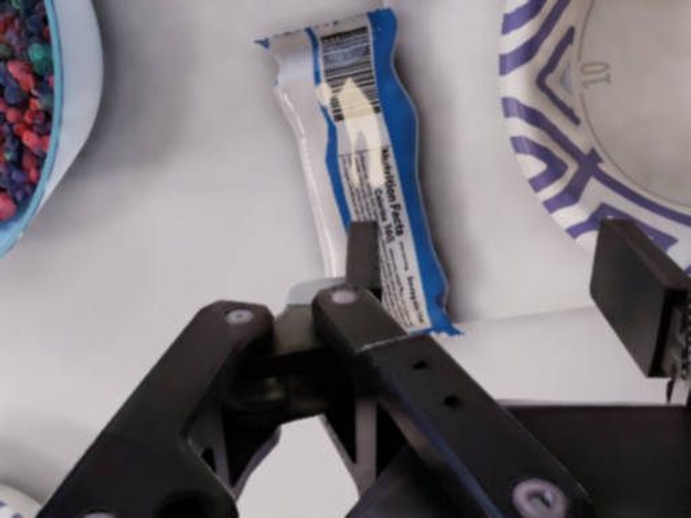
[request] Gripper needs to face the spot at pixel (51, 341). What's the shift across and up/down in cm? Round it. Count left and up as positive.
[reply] 17, -10
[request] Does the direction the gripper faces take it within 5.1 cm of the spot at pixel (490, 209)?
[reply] yes
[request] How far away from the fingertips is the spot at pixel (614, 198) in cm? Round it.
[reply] 7
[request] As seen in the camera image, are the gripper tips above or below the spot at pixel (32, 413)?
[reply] above
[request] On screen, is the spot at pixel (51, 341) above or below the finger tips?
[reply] below
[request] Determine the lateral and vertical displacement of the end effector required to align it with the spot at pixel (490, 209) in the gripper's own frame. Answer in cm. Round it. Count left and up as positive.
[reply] -2, -2
